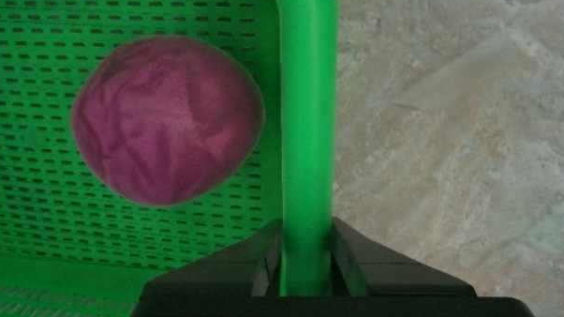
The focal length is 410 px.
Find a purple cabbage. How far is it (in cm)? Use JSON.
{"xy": [157, 137], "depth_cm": 15.1}
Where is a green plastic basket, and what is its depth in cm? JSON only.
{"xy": [302, 109], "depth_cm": 11.1}
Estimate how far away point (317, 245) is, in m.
0.127
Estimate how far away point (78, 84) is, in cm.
22.9
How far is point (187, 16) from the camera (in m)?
0.205
